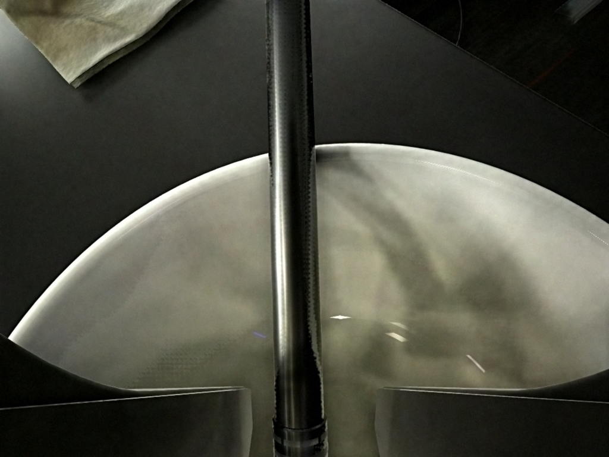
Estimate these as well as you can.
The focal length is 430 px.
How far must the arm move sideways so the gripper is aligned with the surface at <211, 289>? Left: 2.6cm
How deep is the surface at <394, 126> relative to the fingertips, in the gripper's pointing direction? About 9.9cm
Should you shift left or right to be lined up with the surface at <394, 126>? Right
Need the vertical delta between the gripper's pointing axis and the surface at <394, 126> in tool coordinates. Up: 4.6cm
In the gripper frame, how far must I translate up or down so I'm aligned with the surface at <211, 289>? Up: 1.7cm
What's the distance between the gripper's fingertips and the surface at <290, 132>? About 6.0cm
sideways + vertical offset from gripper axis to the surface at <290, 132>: Left: 0.5cm, up: 6.0cm
